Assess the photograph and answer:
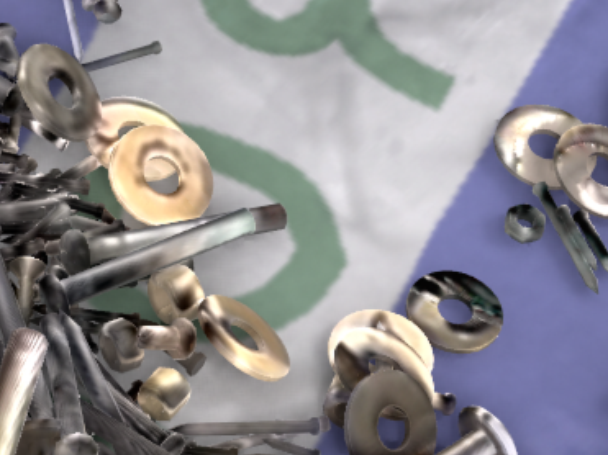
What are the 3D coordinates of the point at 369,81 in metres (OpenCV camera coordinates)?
(0.010, -0.023, 0.638)

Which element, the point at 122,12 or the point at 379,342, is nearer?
the point at 379,342

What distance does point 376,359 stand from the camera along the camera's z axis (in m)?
0.600

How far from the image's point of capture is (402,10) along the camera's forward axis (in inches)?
25.56

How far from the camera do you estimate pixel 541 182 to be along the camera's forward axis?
0.629 metres

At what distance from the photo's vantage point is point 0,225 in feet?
1.975

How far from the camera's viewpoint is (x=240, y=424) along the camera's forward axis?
586mm

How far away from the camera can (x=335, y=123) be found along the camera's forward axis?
631mm

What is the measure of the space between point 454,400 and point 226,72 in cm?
7.0

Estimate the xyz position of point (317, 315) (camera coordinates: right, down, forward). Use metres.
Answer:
(0.002, 0.013, 0.607)

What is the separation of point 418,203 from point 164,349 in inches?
2.21

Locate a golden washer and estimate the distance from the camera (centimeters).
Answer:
(215, 328), 58.9 centimeters

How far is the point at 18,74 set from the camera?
1.998 feet

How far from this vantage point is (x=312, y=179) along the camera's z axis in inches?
24.55

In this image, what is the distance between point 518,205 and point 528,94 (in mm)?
26

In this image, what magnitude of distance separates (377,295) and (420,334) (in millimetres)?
10
